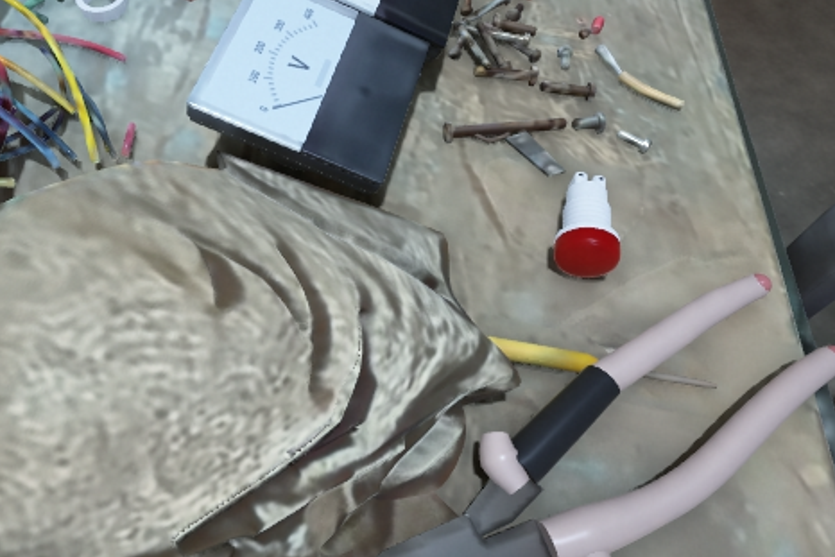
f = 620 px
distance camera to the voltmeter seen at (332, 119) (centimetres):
27
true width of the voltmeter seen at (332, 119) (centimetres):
9
